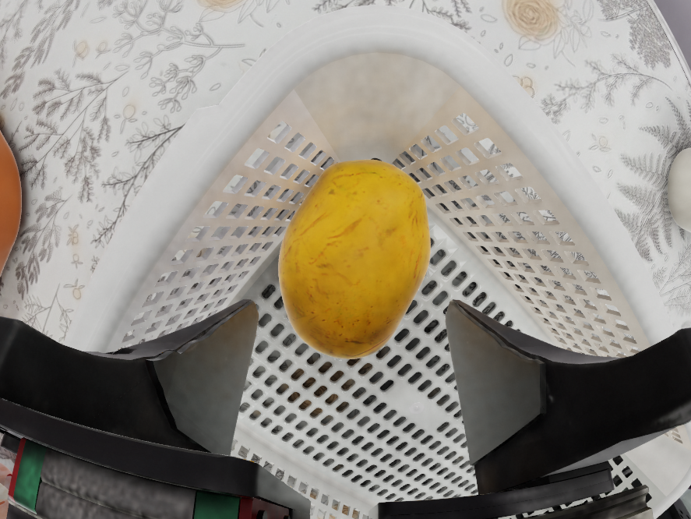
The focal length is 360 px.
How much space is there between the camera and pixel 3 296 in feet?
0.711

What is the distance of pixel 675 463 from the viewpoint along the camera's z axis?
0.150 metres

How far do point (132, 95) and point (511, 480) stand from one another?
0.260m

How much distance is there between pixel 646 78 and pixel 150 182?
0.974 feet

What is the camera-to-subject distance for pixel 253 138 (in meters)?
0.094

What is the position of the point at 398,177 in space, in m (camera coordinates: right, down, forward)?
(0.021, -0.033, 0.141)

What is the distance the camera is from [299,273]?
140 mm

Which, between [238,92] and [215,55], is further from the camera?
[215,55]

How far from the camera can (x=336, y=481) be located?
24.5 cm

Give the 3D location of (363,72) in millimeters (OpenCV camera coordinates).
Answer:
(5, -54, 96)

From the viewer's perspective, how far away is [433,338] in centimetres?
21.2

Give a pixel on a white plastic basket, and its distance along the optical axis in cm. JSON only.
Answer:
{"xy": [375, 86], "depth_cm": 10.5}

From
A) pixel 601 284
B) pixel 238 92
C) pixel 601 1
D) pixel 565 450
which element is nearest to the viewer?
pixel 565 450

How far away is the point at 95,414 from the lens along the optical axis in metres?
0.051

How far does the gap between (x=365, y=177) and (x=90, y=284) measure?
0.349 feet

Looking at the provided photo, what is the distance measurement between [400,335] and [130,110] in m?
0.220

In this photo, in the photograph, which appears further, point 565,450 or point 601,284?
point 601,284

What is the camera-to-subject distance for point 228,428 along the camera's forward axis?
0.373 ft
